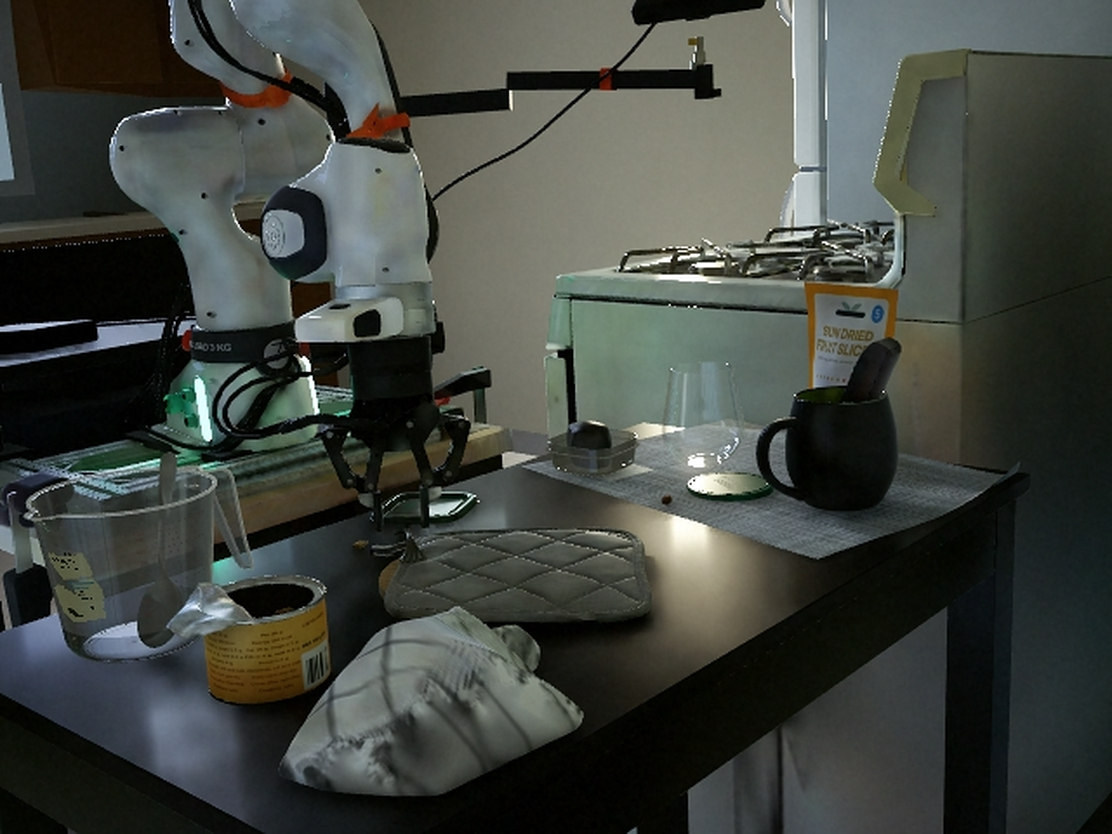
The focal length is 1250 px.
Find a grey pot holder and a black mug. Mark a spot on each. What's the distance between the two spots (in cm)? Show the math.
Grey pot holder: pixel (541, 574), depth ~ 101.4 cm
Black mug: pixel (838, 457), depth ~ 114.9 cm
Difference across the image ~ 28.7 cm
Depth difference = 114.9 - 101.4 = 13.5 cm
Total distance = sqrt(difference across the image**2 + depth difference**2) = sqrt(28.7**2 + 13.5**2) = 31.7 cm
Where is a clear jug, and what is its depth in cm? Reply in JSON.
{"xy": [92, 537], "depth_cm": 87.9}
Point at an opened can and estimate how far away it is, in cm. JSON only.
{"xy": [237, 645], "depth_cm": 82.7}
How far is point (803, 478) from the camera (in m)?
1.18
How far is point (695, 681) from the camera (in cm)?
85.2
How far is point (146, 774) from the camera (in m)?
0.75
